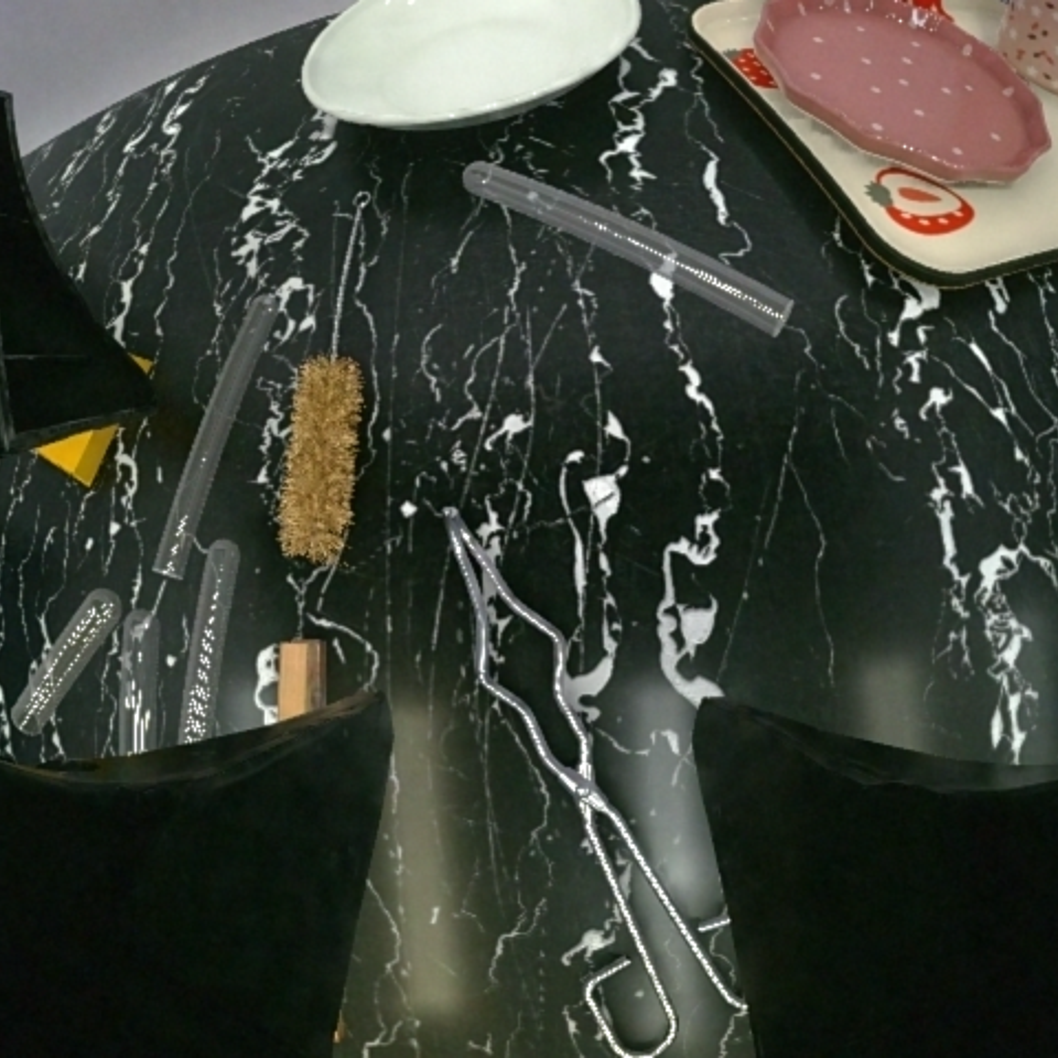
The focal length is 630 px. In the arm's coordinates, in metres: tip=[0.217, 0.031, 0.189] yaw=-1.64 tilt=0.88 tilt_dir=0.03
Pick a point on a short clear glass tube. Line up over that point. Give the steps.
Short clear glass tube: at (38, 699)
Where the gripper would land: (585, 687)
Offset right in the image ≈ -0.273 m
Offset up in the image ≈ -0.025 m
Image right, in the arm's axes = (cos(yaw), sin(yaw)) = (cos(-1.64), sin(-1.64)) = (-0.069, -0.998)
Image up, in the arm's axes = (-sin(yaw), cos(yaw)) = (0.998, -0.069)
Move = offset right × image right + offset up × image up = -0.273 × (-0.069, -0.998) + (-0.025) × (0.998, -0.069) = (-0.006, 0.274) m
Target = tip + move = (0.217, 0.031) + (-0.006, 0.274) = (0.211, 0.305) m
Distance to move = √((-0.006)² + 0.274²) = 0.274 m
Lined up to begin with (within 0.02 m)? 0.274 ≥ 0.02, so no
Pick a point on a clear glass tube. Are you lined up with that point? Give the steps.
Clear glass tube: at (743, 305)
Where the gripper would land: (585, 687)
Offset right in the image ≈ 0.072 m
Offset up in the image ≈ 0.152 m
Image right, in the arm's axes = (cos(yaw), sin(yaw)) = (cos(-1.64), sin(-1.64)) = (-0.069, -0.998)
Image up, in the arm's axes = (-sin(yaw), cos(yaw)) = (0.998, -0.069)
Move = offset right × image right + offset up × image up = 0.072 × (-0.069, -0.998) + 0.152 × (0.998, -0.069) = (0.147, -0.082) m
Target = tip + move = (0.217, 0.031) + (0.147, -0.082) = (0.364, -0.051) m
Distance to move = √(0.147² + (-0.082)²) = 0.168 m
Lined up (within 0.02 m)? 0.168 ≥ 0.02, so no
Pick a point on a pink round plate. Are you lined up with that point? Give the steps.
Pink round plate: at (891, 93)
Where the gripper would land: (585, 687)
Offset right in the image ≈ 0.197 m
Offset up in the image ≈ 0.323 m
Image right, in the arm's axes = (cos(yaw), sin(yaw)) = (cos(-1.64), sin(-1.64)) = (-0.069, -0.998)
Image up, in the arm's axes = (-sin(yaw), cos(yaw)) = (0.998, -0.069)
Move = offset right × image right + offset up × image up = 0.197 × (-0.069, -0.998) + 0.323 × (0.998, -0.069) = (0.309, -0.219) m
Target = tip + move = (0.217, 0.031) + (0.309, -0.219) = (0.526, -0.188) m
Distance to move = √(0.309² + (-0.219)²) = 0.379 m
Lined up (within 0.02 m)? 0.379 ≥ 0.02, so no
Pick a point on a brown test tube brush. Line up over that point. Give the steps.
Brown test tube brush: at (316, 512)
Where the gripper would land: (585, 687)
Offset right in the image ≈ -0.107 m
Offset up in the image ≈ 0.067 m
Image right, in the arm's axes = (cos(yaw), sin(yaw)) = (cos(-1.64), sin(-1.64)) = (-0.069, -0.998)
Image up, in the arm's axes = (-sin(yaw), cos(yaw)) = (0.998, -0.069)
Move = offset right × image right + offset up × image up = -0.107 × (-0.069, -0.998) + 0.067 × (0.998, -0.069) = (0.074, 0.102) m
Target = tip + move = (0.217, 0.031) + (0.074, 0.102) = (0.291, 0.133) m
Distance to move = √(0.074² + 0.102²) = 0.126 m
Lined up to begin with (within 0.02 m)? 0.126 ≥ 0.02, so no
